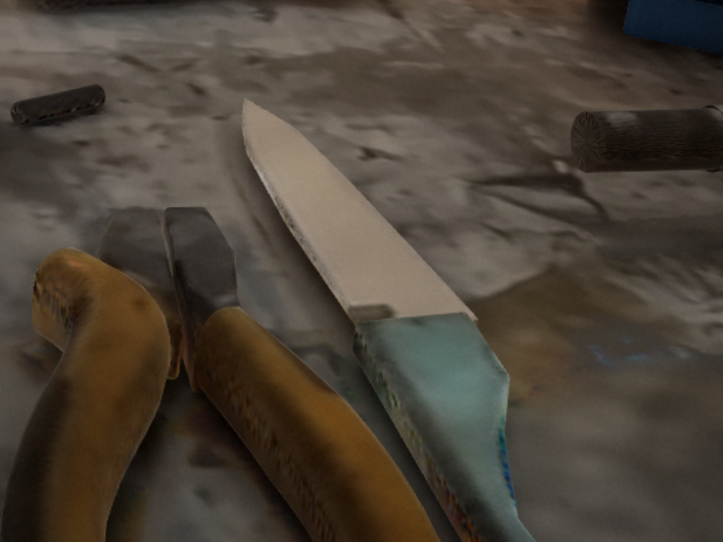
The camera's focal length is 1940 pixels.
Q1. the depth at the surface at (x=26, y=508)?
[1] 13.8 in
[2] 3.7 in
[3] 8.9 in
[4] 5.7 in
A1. [3]

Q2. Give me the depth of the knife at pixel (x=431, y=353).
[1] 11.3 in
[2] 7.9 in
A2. [1]

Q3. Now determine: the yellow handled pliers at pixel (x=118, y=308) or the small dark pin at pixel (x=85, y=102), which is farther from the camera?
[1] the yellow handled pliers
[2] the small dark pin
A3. [2]

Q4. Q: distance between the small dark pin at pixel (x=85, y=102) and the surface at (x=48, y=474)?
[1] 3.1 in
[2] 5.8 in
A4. [2]

